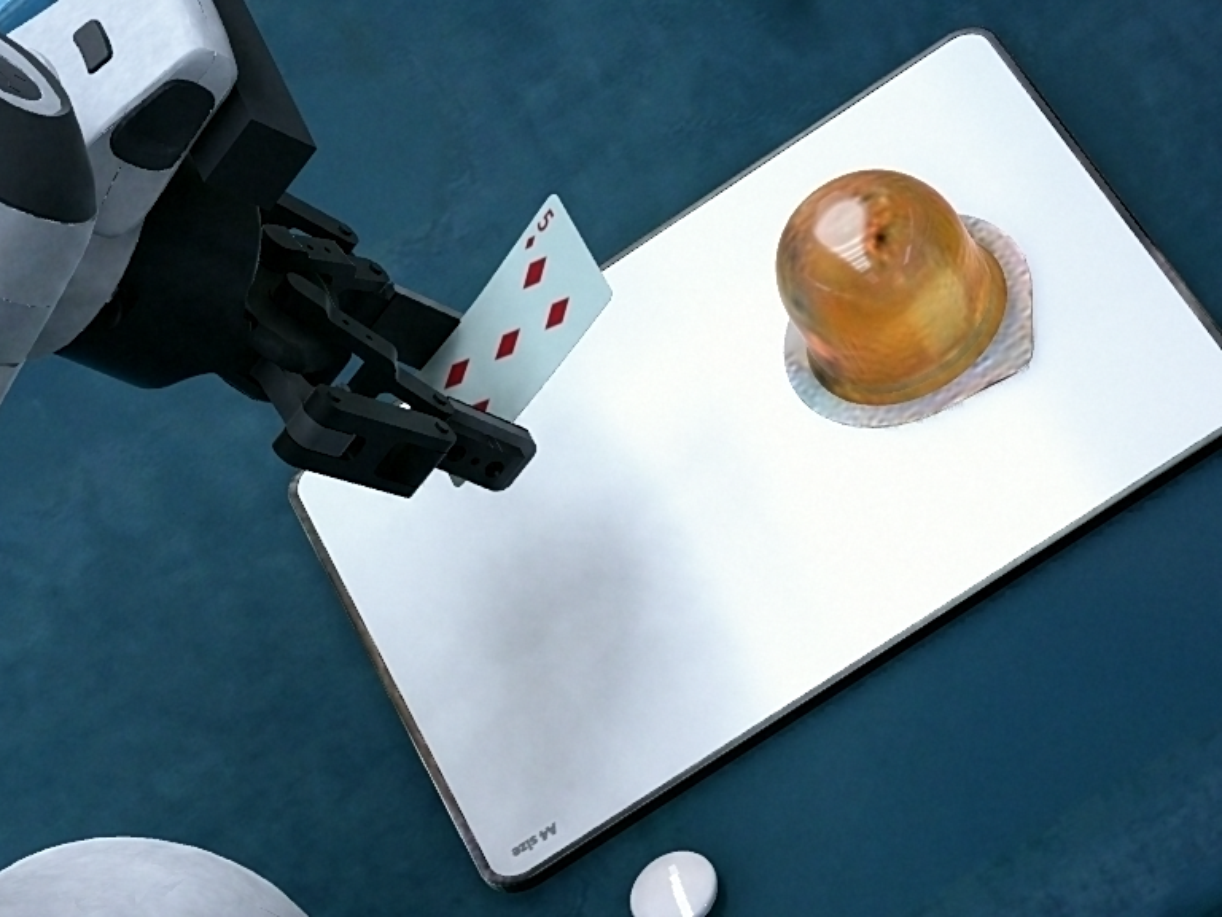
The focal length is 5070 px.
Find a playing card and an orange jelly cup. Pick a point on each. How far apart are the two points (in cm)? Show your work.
Playing card: at (517, 328), depth ≈ 162.8 cm
Orange jelly cup: at (880, 242), depth ≈ 164.9 cm
Difference in the image plane ≈ 12.2 cm
Depth difference = 164.9 - 162.8 = 2.1 cm
Straight-line distance = √(difference in the image plane² + depth difference²) = √(12.2² + 2.1²) = 12.4 cm
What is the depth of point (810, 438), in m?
1.69
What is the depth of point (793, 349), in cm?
171.3
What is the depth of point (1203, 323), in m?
1.64
